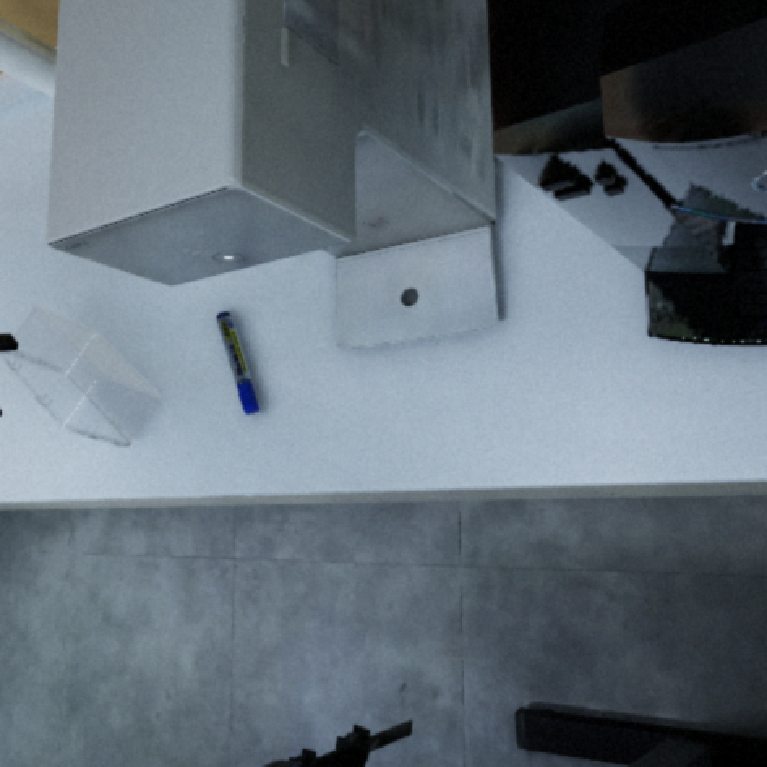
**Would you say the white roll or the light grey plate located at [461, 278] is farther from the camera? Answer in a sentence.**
The white roll is more distant.

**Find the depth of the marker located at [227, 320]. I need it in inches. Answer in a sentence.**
The camera is 39.5 inches from the marker located at [227, 320].

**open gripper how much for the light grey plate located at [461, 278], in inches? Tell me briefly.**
3.6 inches or so.

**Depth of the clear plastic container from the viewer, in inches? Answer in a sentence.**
Its depth is about 39.8 inches.

